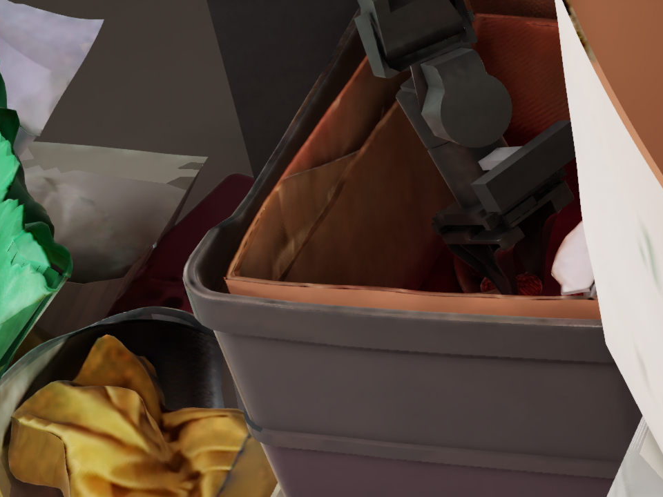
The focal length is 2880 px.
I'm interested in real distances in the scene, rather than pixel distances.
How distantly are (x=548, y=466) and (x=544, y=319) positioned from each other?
0.151 meters

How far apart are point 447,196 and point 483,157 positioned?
0.793 ft

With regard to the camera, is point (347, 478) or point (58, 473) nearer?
point (347, 478)

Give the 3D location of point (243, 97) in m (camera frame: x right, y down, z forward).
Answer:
(-0.079, -0.136, 2.596)

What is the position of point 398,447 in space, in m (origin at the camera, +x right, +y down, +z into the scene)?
(0.051, 0.152, 2.203)

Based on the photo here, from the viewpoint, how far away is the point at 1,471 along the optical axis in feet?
8.865

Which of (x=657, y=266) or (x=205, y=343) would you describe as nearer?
(x=657, y=266)

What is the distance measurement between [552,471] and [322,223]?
11.21 inches

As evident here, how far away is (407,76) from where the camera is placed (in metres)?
2.438

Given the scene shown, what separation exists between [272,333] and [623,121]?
2.069 ft

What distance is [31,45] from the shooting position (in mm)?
2865

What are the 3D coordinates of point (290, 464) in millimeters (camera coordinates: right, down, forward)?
(-32, 171, 2273)

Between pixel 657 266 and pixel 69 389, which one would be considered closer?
pixel 657 266

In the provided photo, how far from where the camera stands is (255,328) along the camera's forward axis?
216.1cm

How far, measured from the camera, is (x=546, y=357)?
2071 millimetres

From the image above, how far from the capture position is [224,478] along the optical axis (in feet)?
8.715

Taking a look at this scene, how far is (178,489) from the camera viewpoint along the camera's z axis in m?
2.654

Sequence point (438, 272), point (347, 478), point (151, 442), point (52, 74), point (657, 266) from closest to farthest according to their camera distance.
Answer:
1. point (657, 266)
2. point (347, 478)
3. point (438, 272)
4. point (151, 442)
5. point (52, 74)

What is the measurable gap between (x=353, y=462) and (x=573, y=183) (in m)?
0.410

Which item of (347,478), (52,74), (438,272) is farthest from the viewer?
(52,74)

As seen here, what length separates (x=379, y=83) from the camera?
7.847 ft

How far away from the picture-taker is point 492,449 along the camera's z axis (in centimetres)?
217.0

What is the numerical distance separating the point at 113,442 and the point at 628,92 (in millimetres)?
949
